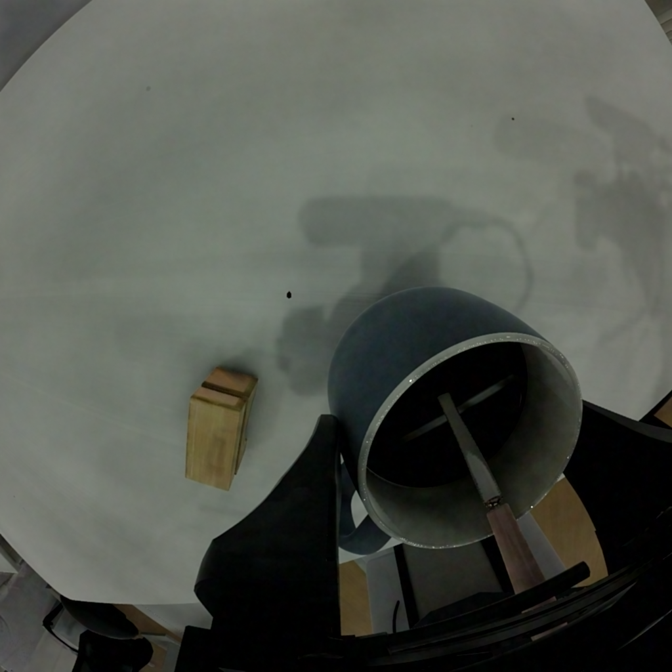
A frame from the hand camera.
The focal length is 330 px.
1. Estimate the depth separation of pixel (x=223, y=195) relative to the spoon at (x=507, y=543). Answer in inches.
3.7
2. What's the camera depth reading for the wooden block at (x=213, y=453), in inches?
6.8
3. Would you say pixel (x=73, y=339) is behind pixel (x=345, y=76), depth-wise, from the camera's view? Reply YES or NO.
YES
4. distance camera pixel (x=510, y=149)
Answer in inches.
6.8
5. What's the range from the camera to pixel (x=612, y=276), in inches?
7.7
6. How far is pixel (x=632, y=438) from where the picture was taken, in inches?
2.7
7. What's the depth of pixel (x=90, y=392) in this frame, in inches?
8.3
